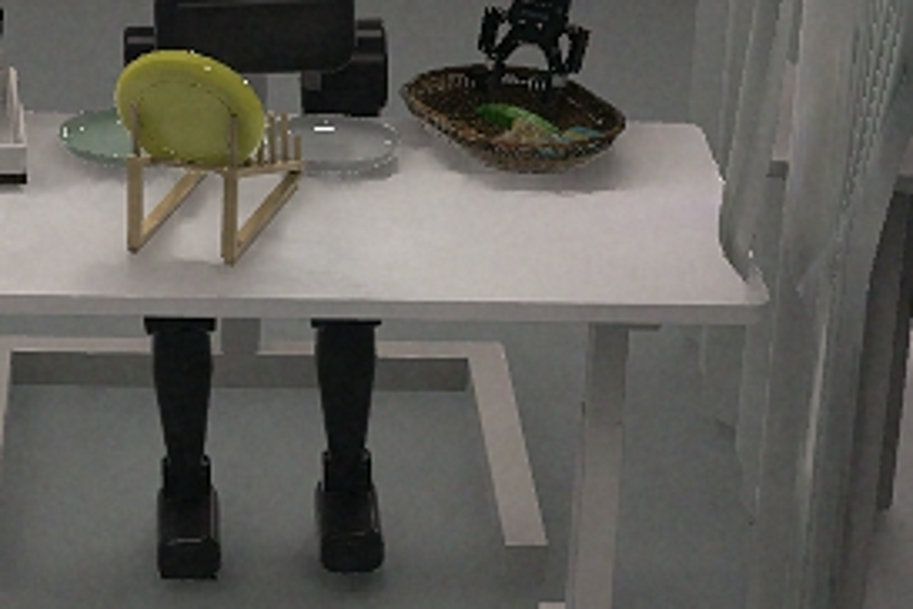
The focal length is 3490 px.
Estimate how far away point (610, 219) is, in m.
4.25
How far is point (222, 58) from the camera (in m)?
4.65
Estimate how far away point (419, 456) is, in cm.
531.5
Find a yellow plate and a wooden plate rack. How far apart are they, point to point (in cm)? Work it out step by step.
Yellow plate: at (182, 115), depth ≈ 402.9 cm
Wooden plate rack: at (265, 212), depth ≈ 418.6 cm
Offset across the image ≈ 14.1 cm
Depth offset = 418.6 - 402.9 = 15.7 cm
Straight-line distance = √(offset across the image² + depth offset²) = √(14.1² + 15.7²) = 21.1 cm
